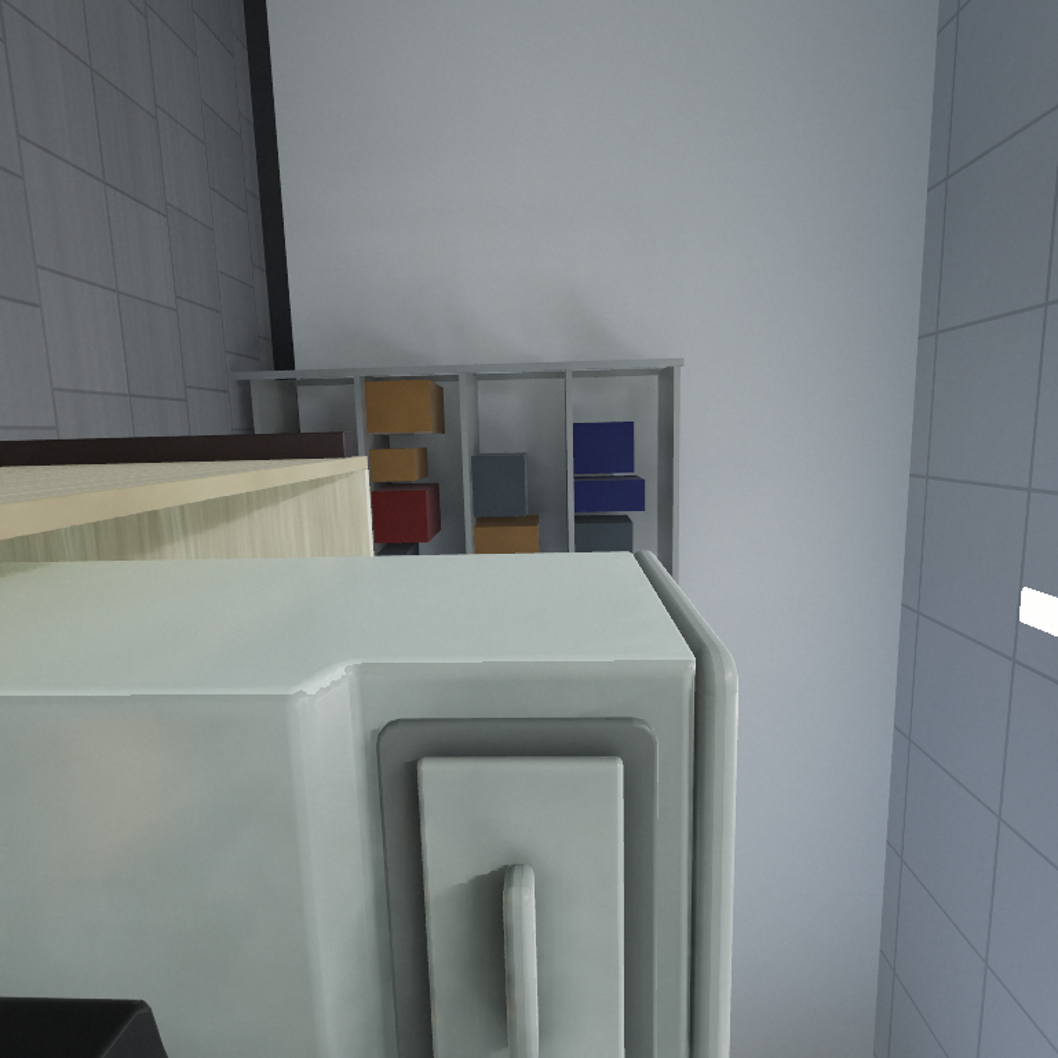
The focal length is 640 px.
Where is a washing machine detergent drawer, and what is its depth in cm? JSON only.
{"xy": [542, 889], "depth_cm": 15.6}
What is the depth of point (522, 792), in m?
0.15
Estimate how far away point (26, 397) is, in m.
1.58
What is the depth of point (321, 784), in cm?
14.7
